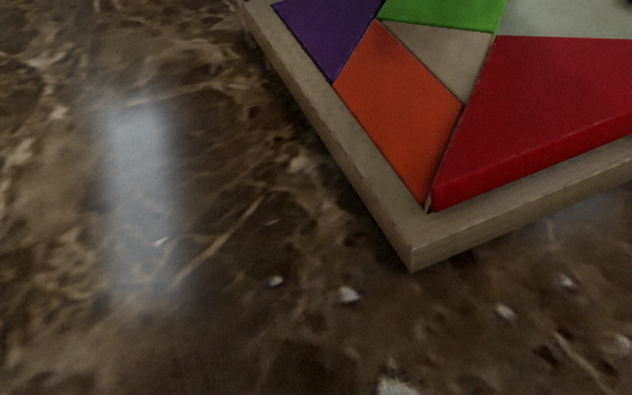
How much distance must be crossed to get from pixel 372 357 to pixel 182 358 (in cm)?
5.3

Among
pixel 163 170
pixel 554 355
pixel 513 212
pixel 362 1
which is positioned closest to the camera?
pixel 554 355

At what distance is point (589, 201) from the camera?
0.19 meters

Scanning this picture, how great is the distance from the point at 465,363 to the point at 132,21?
0.23 m

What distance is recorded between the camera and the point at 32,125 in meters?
0.24

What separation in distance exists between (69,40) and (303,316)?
196 mm

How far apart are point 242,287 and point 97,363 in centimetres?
4.6

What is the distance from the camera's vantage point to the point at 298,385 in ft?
0.51

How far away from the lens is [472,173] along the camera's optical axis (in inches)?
6.73

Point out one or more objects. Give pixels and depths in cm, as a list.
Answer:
- square wooden tray (579,177): 17.9 cm

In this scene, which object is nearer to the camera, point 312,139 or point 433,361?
point 433,361

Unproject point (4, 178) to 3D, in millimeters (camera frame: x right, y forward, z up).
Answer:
(-117, 224, 7)

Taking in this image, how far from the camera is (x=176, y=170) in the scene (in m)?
0.22

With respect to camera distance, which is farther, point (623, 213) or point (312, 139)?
point (312, 139)

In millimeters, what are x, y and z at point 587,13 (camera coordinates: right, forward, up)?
(114, 251, 78)

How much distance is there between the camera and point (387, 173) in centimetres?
18.8

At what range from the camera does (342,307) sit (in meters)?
0.17

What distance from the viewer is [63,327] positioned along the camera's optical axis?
0.578ft
